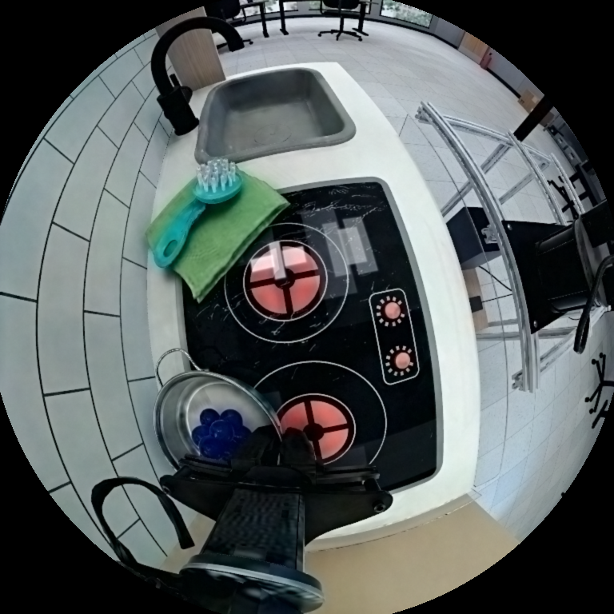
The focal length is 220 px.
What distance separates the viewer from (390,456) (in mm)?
135

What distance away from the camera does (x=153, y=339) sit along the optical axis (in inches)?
6.16

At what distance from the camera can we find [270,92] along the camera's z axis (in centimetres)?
24.5

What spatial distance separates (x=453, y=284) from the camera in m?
0.157

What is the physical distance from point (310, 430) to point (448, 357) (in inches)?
4.81

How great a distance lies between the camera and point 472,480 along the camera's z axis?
0.129 metres

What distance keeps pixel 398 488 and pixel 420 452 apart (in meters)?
0.038

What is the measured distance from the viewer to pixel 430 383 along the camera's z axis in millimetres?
143

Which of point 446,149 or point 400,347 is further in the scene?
point 446,149

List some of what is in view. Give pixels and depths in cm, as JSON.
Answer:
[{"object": "turquoise brush", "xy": [231, 184], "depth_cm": 14.6}]

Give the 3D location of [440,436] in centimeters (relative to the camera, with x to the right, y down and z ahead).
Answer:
(11.0, 10.6, 13.5)

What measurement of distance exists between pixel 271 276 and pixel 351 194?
3.77 inches

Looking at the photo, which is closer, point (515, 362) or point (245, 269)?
point (245, 269)

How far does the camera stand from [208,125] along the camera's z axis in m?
0.189

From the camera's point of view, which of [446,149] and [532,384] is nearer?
[532,384]

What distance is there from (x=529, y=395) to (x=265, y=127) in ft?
5.502

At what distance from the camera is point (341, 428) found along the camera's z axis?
0.460 ft

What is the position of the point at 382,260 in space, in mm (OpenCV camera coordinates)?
(57, -35, 156)
